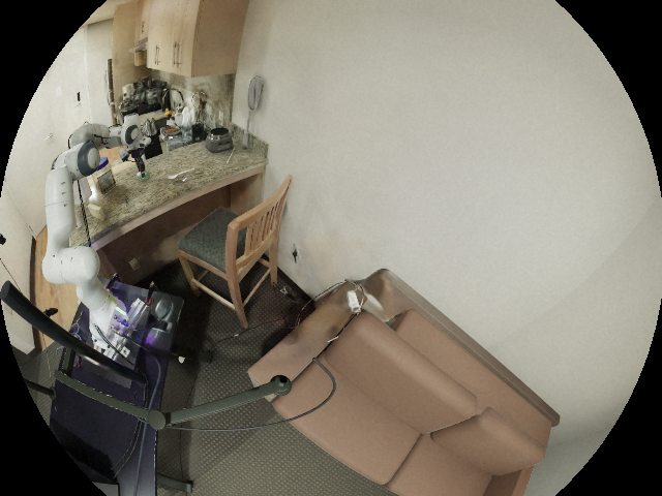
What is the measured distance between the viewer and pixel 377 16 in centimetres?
53.0

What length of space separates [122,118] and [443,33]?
3.108 metres

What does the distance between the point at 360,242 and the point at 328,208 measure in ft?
0.797

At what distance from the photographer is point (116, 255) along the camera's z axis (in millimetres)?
1135

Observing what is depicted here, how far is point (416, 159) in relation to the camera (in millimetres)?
774

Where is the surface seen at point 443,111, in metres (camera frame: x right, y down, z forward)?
(0.378, -0.462, 0.618)

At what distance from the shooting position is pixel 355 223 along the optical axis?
3.679ft

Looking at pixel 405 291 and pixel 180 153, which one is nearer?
pixel 405 291

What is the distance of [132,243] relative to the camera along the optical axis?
1.223 meters

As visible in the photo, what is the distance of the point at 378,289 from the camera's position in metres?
1.136

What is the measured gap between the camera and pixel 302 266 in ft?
5.297

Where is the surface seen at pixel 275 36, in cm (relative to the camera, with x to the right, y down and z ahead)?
(-28.5, -108.9, 80.8)

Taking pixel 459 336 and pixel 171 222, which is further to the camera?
pixel 171 222

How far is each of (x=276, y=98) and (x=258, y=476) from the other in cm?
222.4

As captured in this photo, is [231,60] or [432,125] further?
[231,60]

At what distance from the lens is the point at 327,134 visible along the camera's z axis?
3.163 feet

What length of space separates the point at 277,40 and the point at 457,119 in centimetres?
96.2
